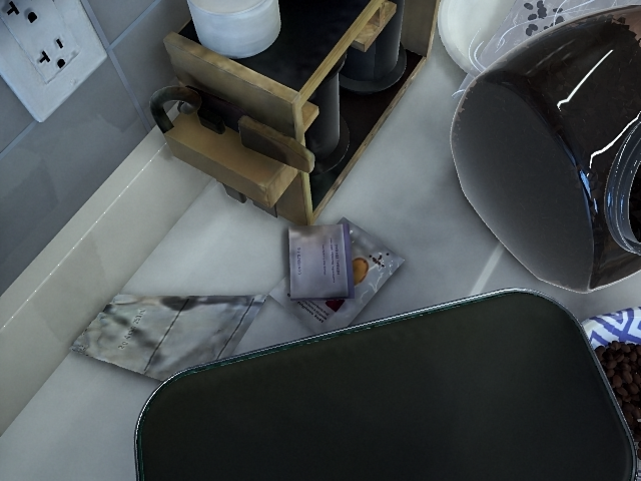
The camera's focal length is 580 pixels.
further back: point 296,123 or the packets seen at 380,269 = The packets seen at 380,269.
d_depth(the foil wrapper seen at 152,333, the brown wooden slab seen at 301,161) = 12.0 centimetres.
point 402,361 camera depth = 30.4 centimetres.
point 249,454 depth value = 28.7 centimetres.
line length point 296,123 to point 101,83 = 15.1 centimetres.
